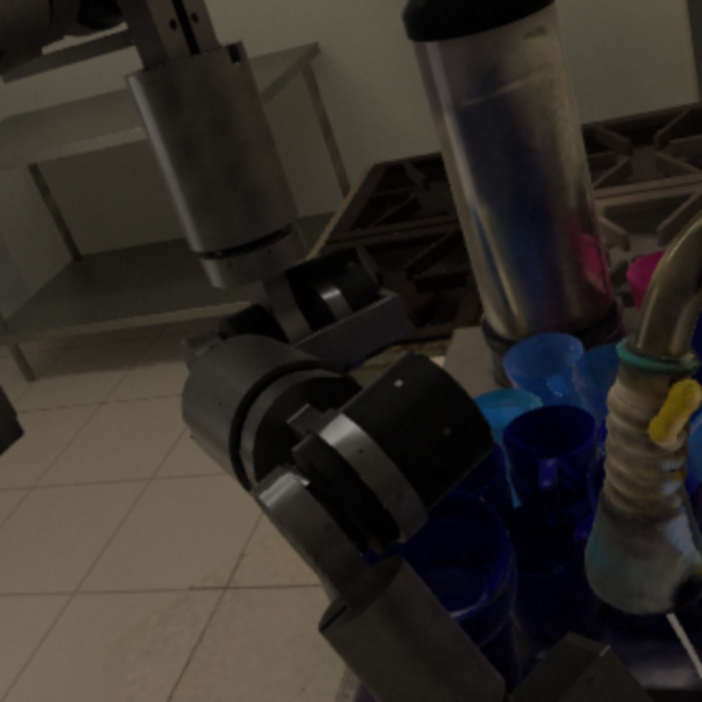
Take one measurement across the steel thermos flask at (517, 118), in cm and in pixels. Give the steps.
True size ≈ 13.9 cm
Edge pixels: (438, 139), (575, 104)
Size in pixels = √((575 - 438)² + (139 - 104)²) = 141 px
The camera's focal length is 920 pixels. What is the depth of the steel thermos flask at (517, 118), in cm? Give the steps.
Depth = focal length × true size / size in pixels = 920 × 13.9 / 141 = 90.7 cm
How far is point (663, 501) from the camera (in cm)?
33.4
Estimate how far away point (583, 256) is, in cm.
95.3
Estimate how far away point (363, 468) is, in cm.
41.0
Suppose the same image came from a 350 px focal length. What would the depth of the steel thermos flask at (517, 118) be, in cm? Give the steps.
Depth = focal length × true size / size in pixels = 350 × 13.9 / 141 = 34.5 cm
